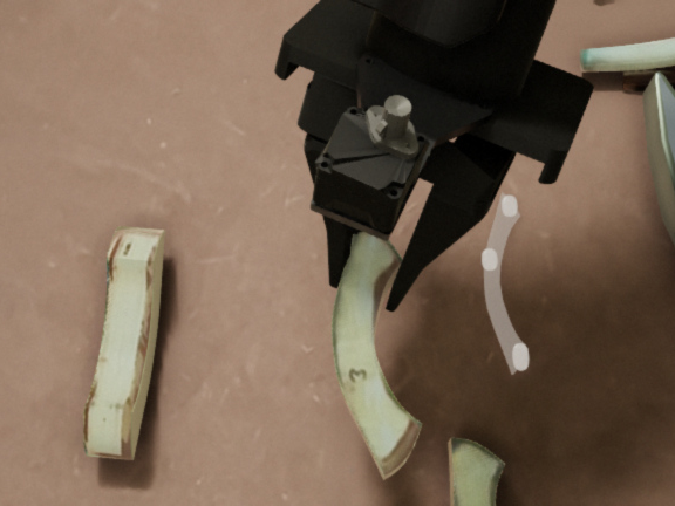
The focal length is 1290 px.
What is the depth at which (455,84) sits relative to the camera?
0.419m

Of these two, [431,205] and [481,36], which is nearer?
[481,36]

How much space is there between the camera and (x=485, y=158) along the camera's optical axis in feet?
1.417

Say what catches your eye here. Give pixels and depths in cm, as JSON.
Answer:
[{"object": "curved numbered block", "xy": [393, 435], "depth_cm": 47.6}, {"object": "clear curved plastic strip", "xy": [496, 308], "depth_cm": 55.2}]

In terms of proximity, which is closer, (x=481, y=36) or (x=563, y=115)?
(x=481, y=36)

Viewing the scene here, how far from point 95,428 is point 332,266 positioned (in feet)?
0.396

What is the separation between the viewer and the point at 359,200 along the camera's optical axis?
0.362 m

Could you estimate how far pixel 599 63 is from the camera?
22.35 inches

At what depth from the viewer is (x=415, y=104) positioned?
40.5 centimetres

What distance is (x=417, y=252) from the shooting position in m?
0.458

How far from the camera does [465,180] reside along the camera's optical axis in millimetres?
428

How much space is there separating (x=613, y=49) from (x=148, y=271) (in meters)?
0.226

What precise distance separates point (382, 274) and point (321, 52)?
0.332 ft

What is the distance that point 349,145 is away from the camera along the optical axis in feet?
1.182

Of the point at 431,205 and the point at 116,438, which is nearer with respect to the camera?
the point at 431,205

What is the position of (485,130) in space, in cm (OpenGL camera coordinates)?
(4.8, 4.0, -41.7)

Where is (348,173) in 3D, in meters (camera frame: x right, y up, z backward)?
(0.003, 0.022, -0.355)

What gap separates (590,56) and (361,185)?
0.246 m
